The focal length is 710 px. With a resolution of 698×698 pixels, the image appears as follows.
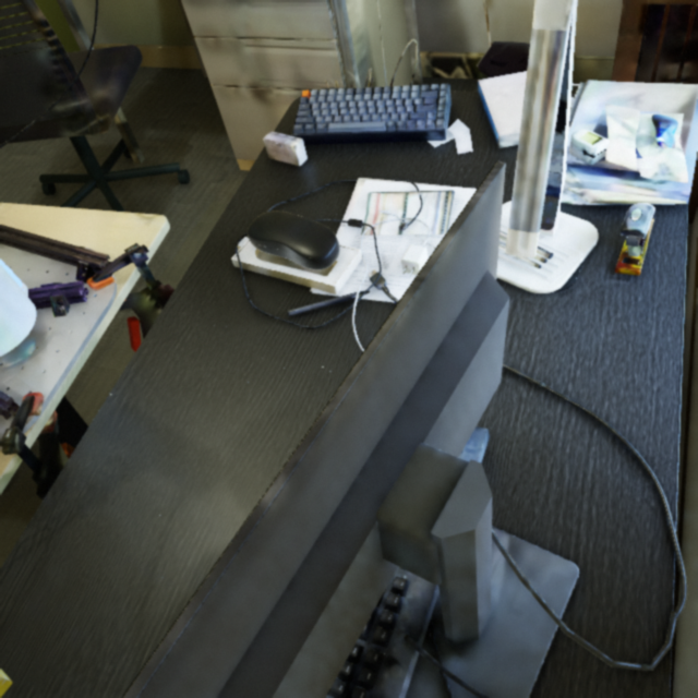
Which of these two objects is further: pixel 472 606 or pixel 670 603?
pixel 670 603

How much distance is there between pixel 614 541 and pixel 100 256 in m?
0.900

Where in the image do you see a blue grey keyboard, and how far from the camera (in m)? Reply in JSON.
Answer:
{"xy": [400, 103], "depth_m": 1.378}

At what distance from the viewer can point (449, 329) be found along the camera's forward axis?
0.666 metres

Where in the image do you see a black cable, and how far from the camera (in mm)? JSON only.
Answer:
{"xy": [663, 648], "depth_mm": 711}

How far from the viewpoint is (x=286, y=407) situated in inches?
39.47

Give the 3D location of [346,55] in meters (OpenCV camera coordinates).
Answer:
(-0.008, -0.880, 2.117)

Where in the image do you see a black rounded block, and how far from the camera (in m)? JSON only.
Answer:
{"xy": [285, 240], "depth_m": 1.149}

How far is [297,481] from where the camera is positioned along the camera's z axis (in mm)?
478

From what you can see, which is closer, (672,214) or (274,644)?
(274,644)

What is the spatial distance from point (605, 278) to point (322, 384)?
45.6cm

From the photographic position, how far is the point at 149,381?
1.074 meters

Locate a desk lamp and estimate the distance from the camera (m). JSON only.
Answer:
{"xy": [553, 34], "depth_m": 0.833}

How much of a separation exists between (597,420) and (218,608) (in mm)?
618

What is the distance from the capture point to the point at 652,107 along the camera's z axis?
1.247 meters

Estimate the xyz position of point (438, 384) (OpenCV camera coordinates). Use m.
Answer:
(0.083, 0.033, 0.649)

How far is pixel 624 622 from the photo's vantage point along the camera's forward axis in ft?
2.463

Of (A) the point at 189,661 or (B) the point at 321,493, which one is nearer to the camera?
(A) the point at 189,661

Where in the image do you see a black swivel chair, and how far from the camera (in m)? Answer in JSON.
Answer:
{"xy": [93, 112], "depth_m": 2.057}

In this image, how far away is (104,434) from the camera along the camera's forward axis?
1.022m

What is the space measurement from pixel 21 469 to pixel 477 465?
167.6 centimetres

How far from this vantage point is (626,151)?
1150mm
